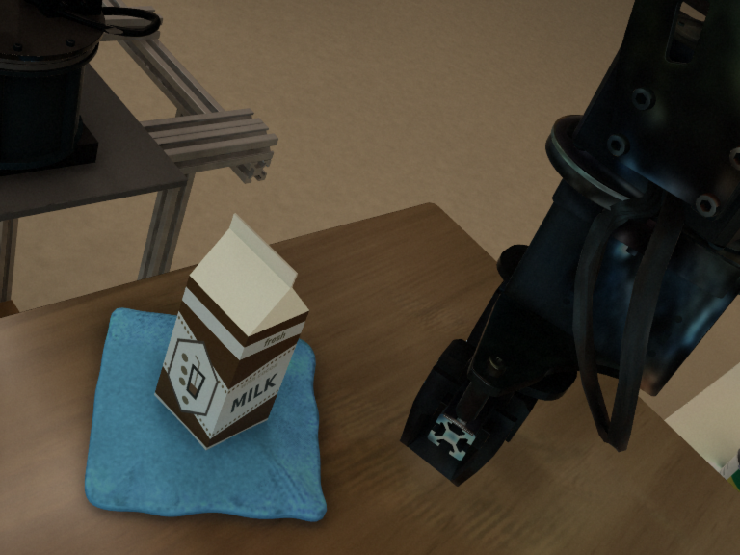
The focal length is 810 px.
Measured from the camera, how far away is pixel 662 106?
17.1 cm

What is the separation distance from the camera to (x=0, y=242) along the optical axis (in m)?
1.024

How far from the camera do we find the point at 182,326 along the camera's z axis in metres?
0.355

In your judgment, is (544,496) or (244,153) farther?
(244,153)

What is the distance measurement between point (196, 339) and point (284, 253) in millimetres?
164

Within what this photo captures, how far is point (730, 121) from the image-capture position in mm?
162

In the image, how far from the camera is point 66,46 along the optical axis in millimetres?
423

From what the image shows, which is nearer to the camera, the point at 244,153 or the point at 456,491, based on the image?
the point at 456,491

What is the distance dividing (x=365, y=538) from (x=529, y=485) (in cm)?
10.8

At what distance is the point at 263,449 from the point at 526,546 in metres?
0.143

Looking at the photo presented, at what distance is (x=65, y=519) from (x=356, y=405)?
0.160 meters

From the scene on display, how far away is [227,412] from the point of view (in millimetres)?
363

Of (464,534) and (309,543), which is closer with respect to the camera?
(309,543)

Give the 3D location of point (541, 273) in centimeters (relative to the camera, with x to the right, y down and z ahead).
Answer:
(4.5, -0.1, 21.3)

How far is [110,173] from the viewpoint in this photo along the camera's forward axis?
0.499 metres

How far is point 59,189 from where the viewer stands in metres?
0.473

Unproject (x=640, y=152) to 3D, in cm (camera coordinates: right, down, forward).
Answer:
(5.9, -2.7, 17.7)

